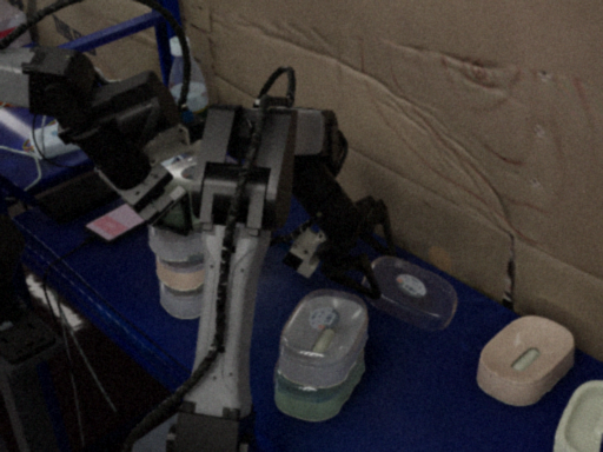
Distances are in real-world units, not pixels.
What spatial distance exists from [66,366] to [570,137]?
165.5 cm

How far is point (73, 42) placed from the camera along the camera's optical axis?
5.430 feet

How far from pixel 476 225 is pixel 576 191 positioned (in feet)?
0.65

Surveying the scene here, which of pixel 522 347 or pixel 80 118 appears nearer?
pixel 80 118

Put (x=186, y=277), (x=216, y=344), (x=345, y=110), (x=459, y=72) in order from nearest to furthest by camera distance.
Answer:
(x=216, y=344), (x=459, y=72), (x=186, y=277), (x=345, y=110)

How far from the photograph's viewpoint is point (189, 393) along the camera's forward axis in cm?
104.9

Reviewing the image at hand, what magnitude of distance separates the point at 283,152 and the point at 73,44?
2.409ft

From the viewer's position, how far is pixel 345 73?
1.49 meters

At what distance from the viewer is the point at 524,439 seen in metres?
1.22

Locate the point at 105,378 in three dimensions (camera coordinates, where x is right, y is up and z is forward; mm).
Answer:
(-475, -369, 2482)

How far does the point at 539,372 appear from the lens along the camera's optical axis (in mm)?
1274

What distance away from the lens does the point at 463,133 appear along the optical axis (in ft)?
4.45

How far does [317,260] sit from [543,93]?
0.39 meters

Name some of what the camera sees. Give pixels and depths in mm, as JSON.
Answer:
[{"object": "peach soap dishes", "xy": [190, 284], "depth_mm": 1403}, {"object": "green soap dish", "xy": [304, 407], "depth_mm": 1255}, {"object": "pinkish rectangular slab", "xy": [111, 221], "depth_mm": 1629}, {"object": "peach dish", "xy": [556, 343], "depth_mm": 1317}]

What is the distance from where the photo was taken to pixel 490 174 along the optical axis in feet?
4.41

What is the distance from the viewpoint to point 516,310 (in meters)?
1.41

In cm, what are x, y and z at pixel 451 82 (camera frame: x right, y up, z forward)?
(19.5, 18.6, 133.2)

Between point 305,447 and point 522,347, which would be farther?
point 522,347
